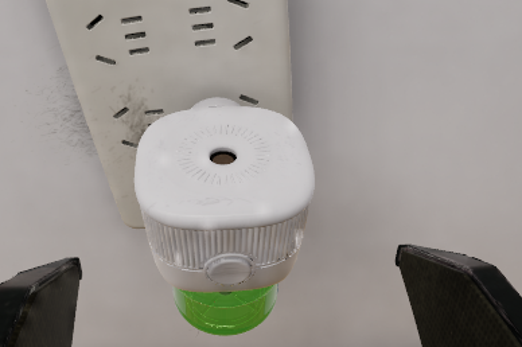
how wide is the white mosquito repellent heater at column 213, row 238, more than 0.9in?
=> Yep
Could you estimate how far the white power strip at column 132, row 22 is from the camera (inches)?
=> 6.1in
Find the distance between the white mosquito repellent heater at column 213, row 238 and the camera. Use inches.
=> 5.2in
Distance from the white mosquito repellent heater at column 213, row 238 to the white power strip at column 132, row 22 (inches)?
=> 3.5in
